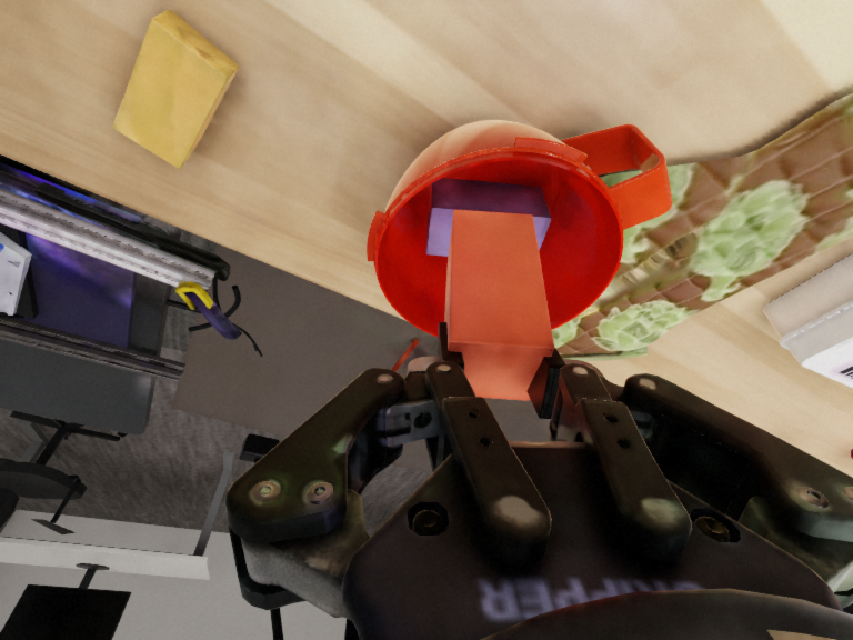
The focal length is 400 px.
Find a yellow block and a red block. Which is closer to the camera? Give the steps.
Yellow block: at (180, 77), depth ≈ 21.3 cm
Red block: at (489, 279), depth ≈ 15.7 cm
Depths: 15.7 < 21.3
Answer: red block
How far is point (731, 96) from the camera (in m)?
0.233
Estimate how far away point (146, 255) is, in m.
0.474
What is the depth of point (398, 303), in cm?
25.8
